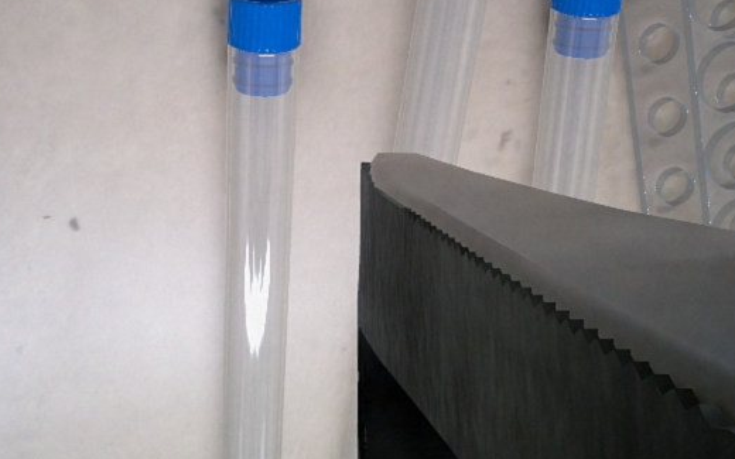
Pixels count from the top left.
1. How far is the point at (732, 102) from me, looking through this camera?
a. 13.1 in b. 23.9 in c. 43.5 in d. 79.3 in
a
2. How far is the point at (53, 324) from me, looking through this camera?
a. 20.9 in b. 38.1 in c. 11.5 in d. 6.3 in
c
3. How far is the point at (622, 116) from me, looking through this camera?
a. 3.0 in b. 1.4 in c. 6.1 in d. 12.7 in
d
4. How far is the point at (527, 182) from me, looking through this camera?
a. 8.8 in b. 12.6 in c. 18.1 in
b
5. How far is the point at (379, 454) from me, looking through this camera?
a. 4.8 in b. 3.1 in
b
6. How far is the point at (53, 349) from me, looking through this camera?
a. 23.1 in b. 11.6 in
b
